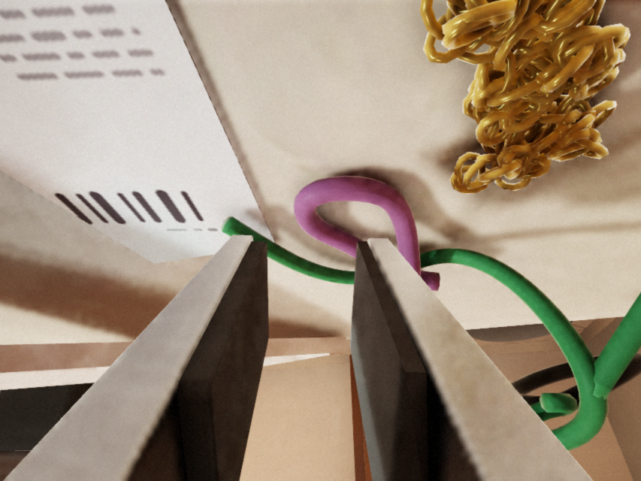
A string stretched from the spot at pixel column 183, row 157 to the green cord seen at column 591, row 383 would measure 106 millimetres.
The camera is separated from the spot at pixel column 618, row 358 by 75 millimetres.
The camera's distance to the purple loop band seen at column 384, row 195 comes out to 88 millimetres.
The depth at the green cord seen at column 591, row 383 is 77 millimetres.
